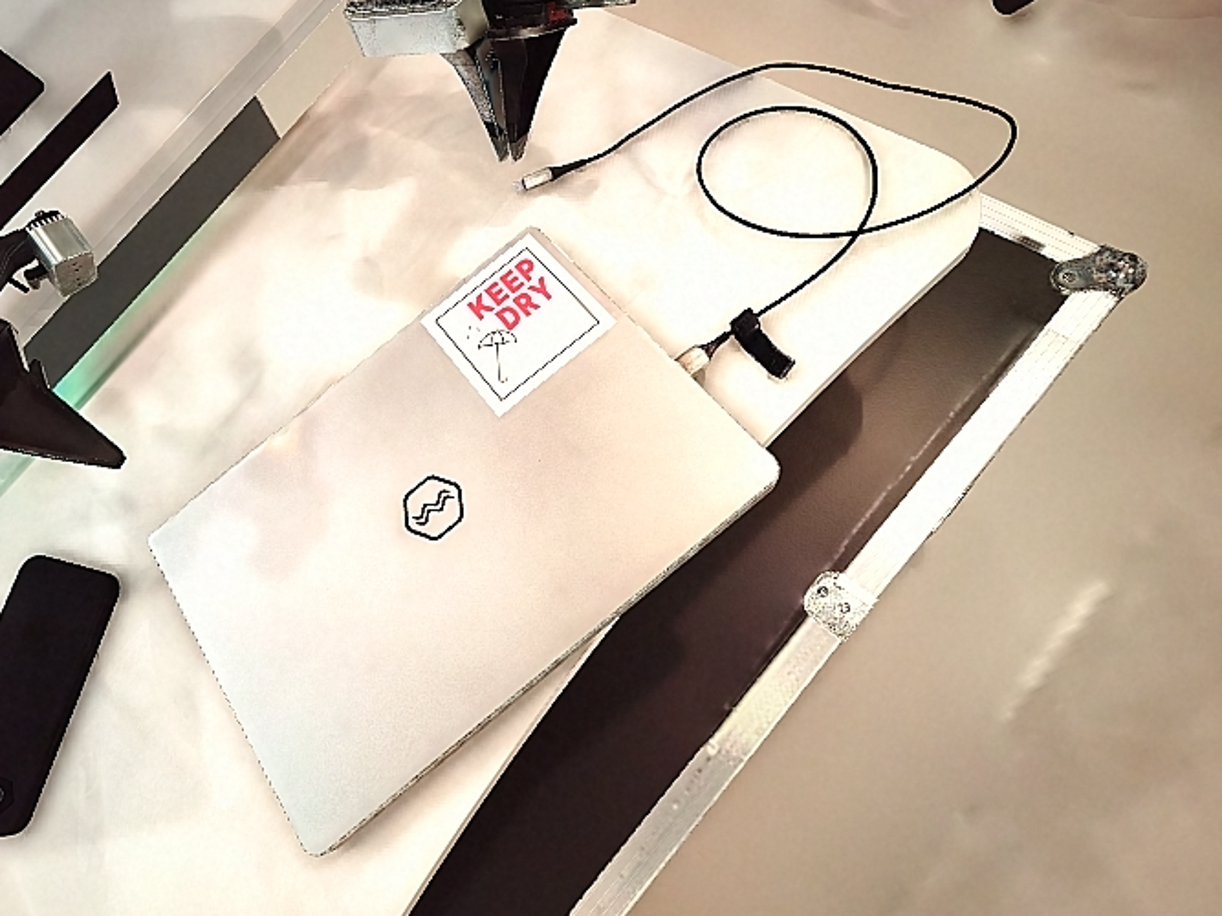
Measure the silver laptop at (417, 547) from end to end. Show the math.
True span ≈ 32.1 cm
Endpoints: (229, 703), (661, 347)
Span in pixels = √((661 - 229)² + (703 - 347)²) = 560 px
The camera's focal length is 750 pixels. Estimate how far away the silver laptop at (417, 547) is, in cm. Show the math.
Distance from the camera = focal length · true span / span in pixels = 750 · 32.1 / 560 = 43.0 cm
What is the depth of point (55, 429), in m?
0.379
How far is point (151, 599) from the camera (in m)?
0.488
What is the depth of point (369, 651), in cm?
41.5
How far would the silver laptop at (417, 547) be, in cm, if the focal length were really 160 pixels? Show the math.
Distance from the camera = focal length · true span / span in pixels = 160 · 32.1 / 560 = 9.2 cm
